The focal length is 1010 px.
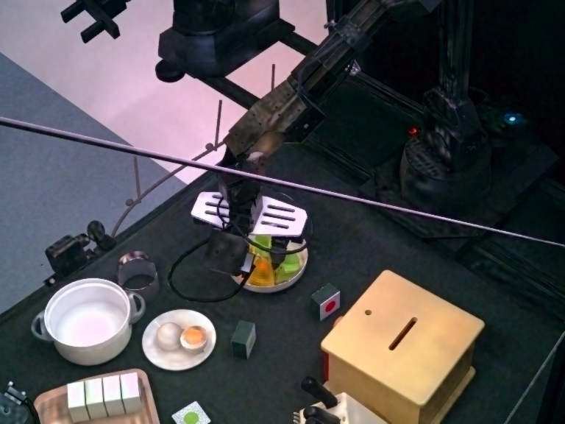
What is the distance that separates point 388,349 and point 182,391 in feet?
0.93

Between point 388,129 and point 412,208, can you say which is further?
point 388,129

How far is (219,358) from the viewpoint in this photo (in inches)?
53.12

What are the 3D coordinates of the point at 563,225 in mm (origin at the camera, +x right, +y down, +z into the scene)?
(418, 20, 1493)

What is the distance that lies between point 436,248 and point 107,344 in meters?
0.49

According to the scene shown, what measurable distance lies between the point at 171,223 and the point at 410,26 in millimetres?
484

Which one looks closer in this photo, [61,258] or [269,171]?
[61,258]

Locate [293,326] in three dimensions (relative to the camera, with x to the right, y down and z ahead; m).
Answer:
(0.015, 0.157, 1.382)

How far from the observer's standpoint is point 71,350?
1.31m

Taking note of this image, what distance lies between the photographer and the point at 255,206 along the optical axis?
127.8 cm

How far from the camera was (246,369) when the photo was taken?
52.60 inches

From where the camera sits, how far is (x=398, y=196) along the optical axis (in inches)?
58.75

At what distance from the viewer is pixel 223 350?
135.9 cm

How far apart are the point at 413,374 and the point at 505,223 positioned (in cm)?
39.5

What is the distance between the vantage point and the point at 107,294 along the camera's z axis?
4.553ft

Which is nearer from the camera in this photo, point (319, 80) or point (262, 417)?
point (319, 80)

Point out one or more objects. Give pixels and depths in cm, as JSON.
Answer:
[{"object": "white pot", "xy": [84, 314], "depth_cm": 140.2}, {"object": "white egg", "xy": [165, 338], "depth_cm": 134.3}, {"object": "grey biscuit cutter", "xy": [137, 266], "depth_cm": 143.9}, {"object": "dark green block", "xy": [246, 330], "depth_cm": 133.4}]

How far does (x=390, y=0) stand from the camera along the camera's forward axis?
116.1cm
